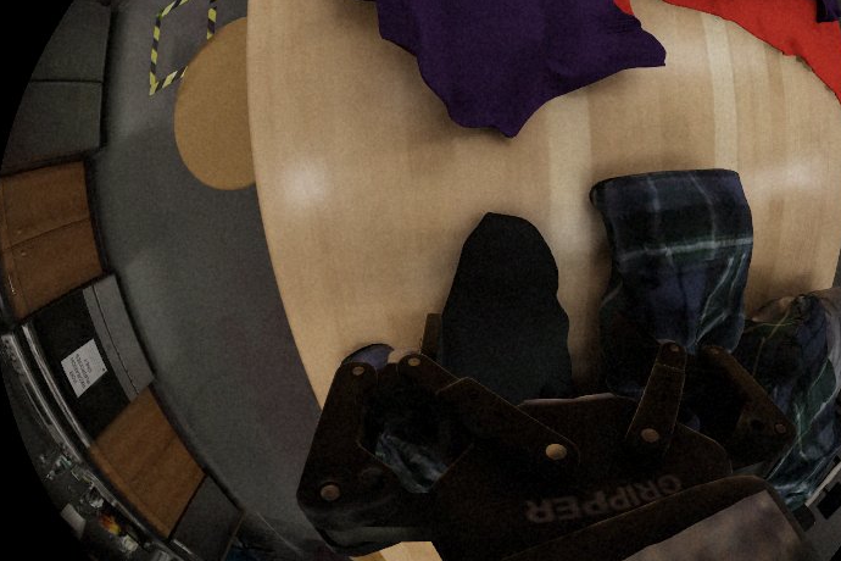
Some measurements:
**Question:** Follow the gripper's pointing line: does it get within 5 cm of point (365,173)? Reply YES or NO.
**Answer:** NO.

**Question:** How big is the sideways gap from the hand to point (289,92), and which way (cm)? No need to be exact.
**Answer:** 13 left

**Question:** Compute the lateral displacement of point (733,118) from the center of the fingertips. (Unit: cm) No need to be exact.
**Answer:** 16 right

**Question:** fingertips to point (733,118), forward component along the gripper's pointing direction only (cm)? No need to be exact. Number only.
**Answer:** 4

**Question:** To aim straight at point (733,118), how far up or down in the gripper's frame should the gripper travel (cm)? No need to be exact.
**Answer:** 13 up

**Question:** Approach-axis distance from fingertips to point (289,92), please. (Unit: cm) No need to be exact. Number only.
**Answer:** 3

